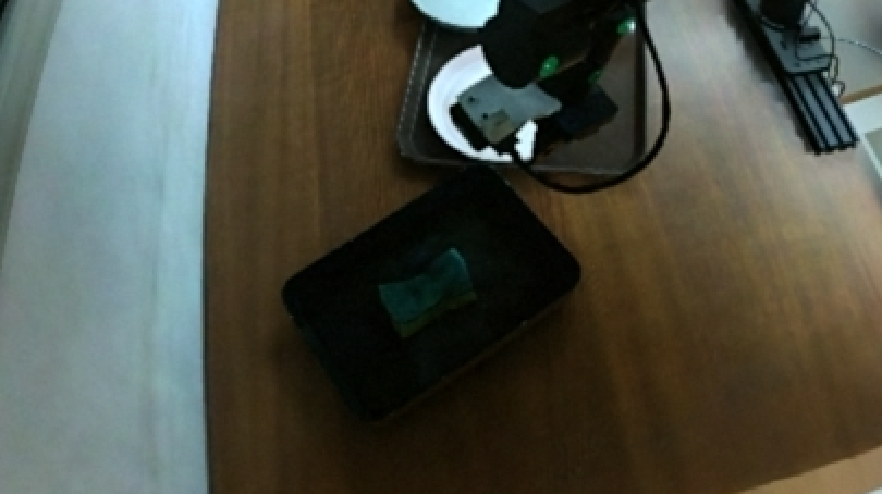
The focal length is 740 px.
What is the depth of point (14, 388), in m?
0.39
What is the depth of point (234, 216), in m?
0.84
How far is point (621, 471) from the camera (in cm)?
65.7
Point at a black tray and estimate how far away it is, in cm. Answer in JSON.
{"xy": [521, 294], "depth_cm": 75.9}
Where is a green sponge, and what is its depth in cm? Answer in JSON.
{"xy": [436, 297], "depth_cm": 74.4}
